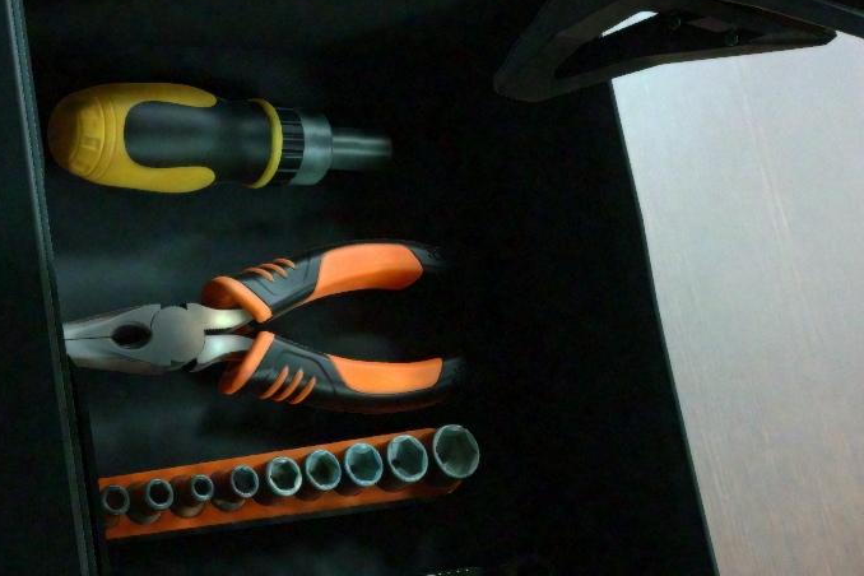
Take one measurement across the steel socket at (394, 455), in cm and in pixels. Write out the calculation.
Actual size ≈ 1.3 cm
Endpoints: (388, 440), (407, 484)
Size in the image = √((407 − 388)² + (484 − 440)²) = 48 px
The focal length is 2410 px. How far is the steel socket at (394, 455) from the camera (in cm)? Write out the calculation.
Depth = focal length × actual size ÷ size in the image = 2410 × 1.3 ÷ 48 = 65.3 cm
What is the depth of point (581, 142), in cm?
69.2
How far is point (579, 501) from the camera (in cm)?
69.1
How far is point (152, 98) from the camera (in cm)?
65.8
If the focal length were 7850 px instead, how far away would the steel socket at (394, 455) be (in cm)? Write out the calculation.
Depth = focal length × actual size ÷ size in the image = 7850 × 1.3 ÷ 48 = 212.6 cm
